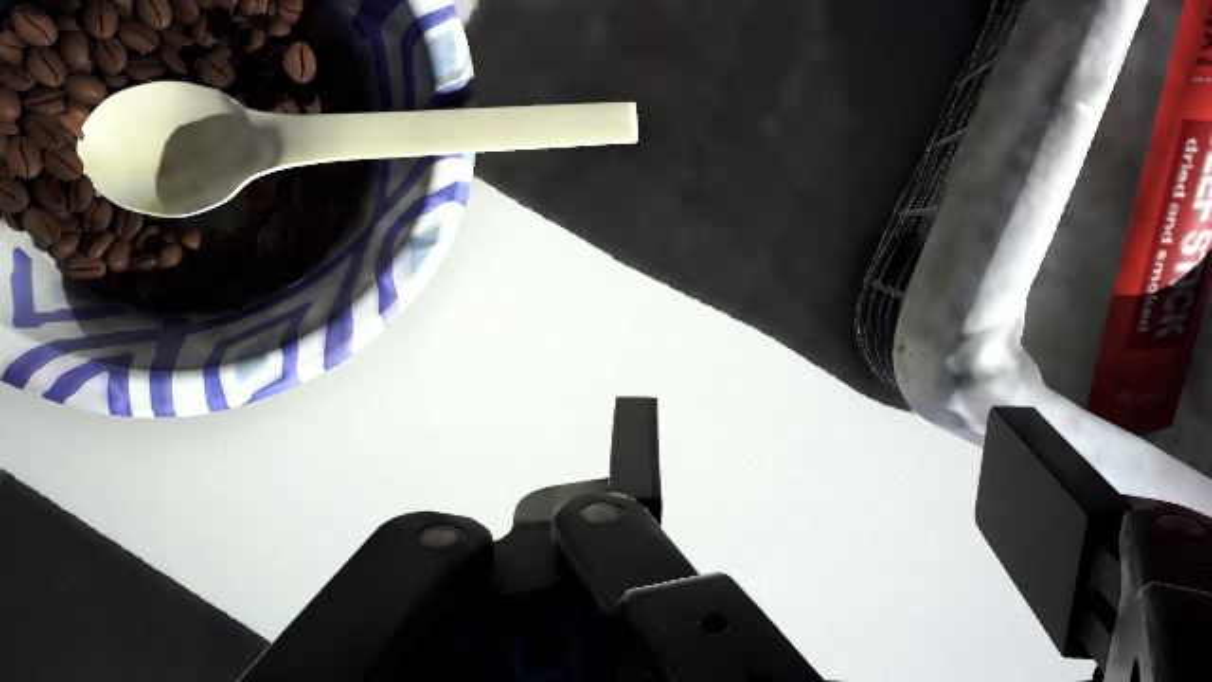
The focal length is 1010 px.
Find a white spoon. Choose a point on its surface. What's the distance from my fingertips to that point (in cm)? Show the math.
Where the fingertips would meet: pixel (812, 450), depth ≈ 16.8 cm
White spoon: pixel (156, 165), depth ≈ 27.4 cm
Forward = object depth − fingertip depth = 27.4 − 16.8 = 10.6 cm
Right of the fingertips ≈ -15.6 cm
Down from the fingertips ≈ -6.6 cm
Total distance = √(forward² + right² + down²) = √(10.6² + (-15.6)² + (-6.6)²) = 20.0 cm
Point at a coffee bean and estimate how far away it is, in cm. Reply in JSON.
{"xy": [46, 97], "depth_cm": 26.2}
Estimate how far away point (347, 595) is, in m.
0.102
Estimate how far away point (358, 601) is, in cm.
10.2
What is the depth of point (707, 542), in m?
0.312
